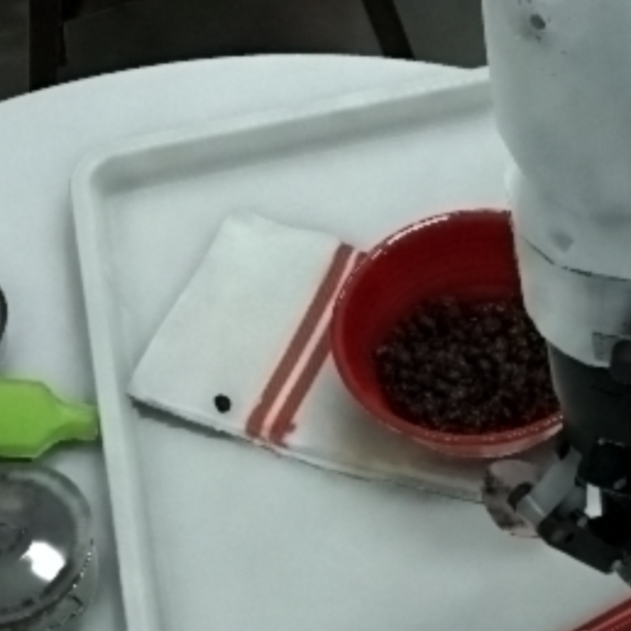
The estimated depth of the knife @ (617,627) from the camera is 1.1 m.
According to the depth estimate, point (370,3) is 2.1 m from the camera.
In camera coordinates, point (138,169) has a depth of 1.3 m.
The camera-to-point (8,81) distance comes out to 2.5 m.
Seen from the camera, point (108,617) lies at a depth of 1.2 m.
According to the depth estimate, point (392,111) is 1.3 m from the camera.
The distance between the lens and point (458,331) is 1.2 m.
